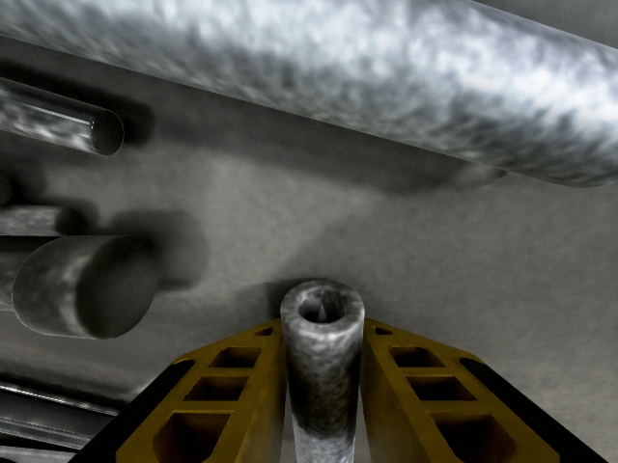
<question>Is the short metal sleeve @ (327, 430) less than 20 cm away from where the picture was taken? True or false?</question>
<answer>true</answer>
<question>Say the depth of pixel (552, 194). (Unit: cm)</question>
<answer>7.2 cm</answer>
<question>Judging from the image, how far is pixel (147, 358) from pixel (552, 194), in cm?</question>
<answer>15.5 cm</answer>
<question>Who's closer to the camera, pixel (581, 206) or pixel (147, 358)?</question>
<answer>pixel (581, 206)</answer>
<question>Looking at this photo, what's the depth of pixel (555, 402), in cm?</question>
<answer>11.3 cm</answer>
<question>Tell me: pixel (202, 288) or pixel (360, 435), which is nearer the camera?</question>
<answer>pixel (202, 288)</answer>
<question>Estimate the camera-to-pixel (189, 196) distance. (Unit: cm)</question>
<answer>7.4 cm</answer>
